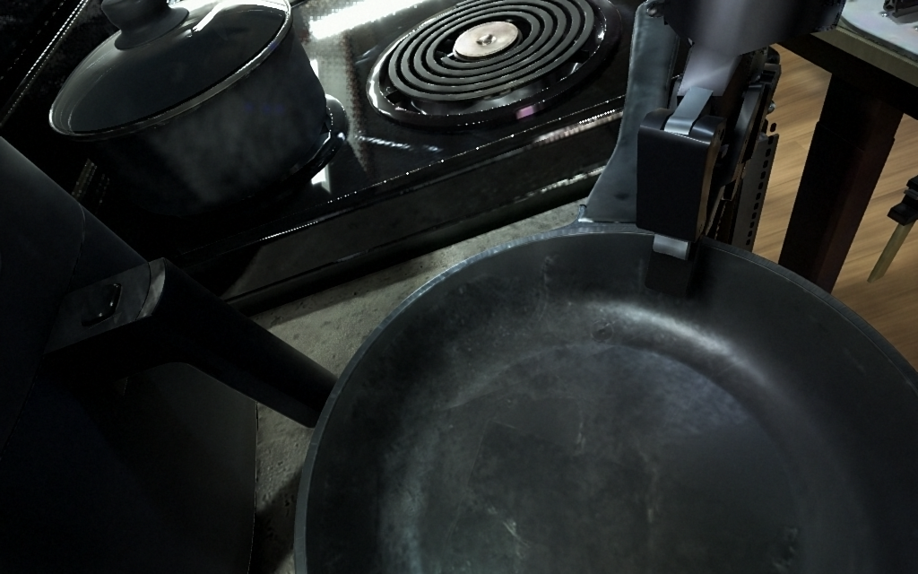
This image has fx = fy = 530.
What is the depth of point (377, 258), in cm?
41.9
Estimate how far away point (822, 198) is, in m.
0.77
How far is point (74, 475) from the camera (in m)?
0.20
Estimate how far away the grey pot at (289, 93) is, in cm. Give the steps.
True size ~ 16.9 cm
Edges: (113, 182), (319, 81)
Apparent size = sqrt((319 - 113)**2 + (182 - 81)**2) = 229 px
Distance = focal length * true size / apparent size = 530 * 16.9 / 229 = 39.1 cm
